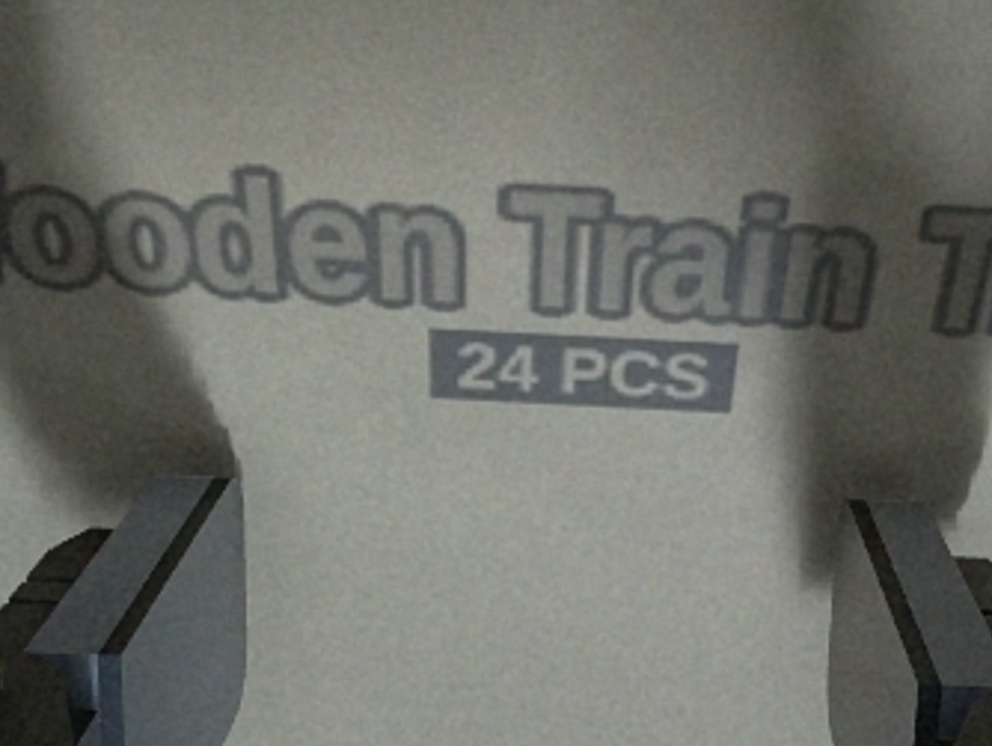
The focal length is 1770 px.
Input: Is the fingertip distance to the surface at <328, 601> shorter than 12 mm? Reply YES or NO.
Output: NO
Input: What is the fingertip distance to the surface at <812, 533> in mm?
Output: 25 mm
